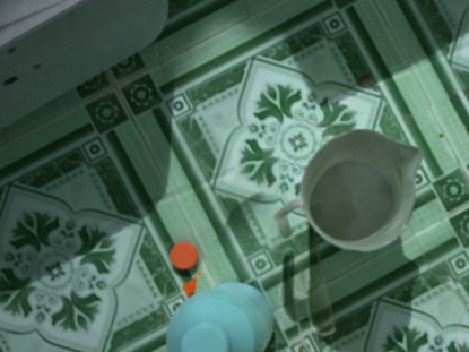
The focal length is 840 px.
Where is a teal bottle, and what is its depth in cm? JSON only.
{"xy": [216, 348], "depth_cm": 68.6}
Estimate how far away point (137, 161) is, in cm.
93.6
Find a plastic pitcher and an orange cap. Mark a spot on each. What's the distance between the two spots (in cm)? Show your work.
Plastic pitcher: pixel (357, 207), depth: about 93.9 cm
Orange cap: pixel (187, 258), depth: about 91.9 cm
Gap across the image: about 19.5 cm
Depth gap = 93.9 - 91.9 = 2.0 cm
Distance = sqrt(gap across the image^2 + depth gap^2) = sqrt(19.5^2 + 2.0^2) = 19.6 cm
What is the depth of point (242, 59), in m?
0.949
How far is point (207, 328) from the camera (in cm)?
68.6
